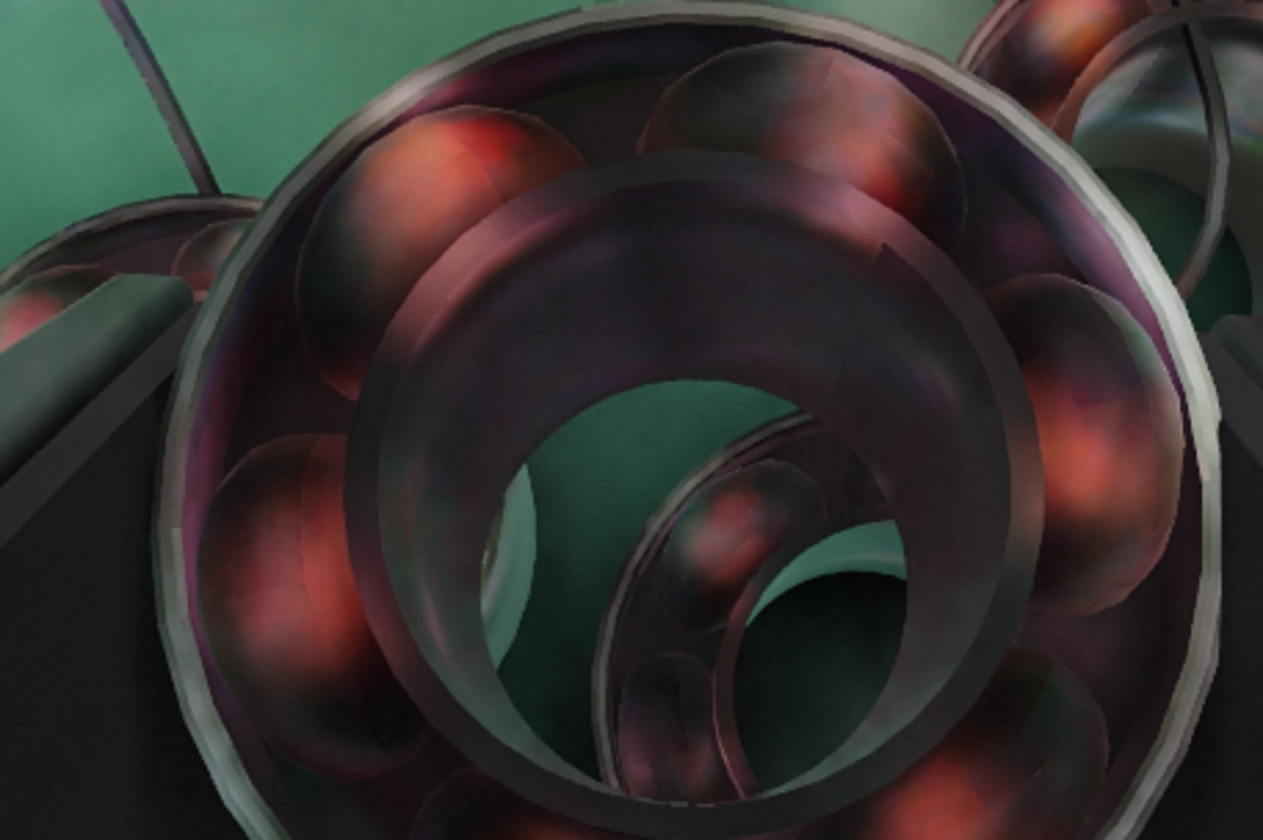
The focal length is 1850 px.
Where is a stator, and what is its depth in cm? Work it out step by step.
Pixel: (1010, 498)
Opposite edges: (155, 497), (1221, 497)
Size in pixels = 1221 - 155 = 1066 px
True size ≈ 4.5 cm
Depth = focal length · true size / size in pixels = 1850 · 4.5 / 1066 = 7.8 cm
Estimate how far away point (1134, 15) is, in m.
0.14
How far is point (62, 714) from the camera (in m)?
0.07
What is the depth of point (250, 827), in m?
0.07
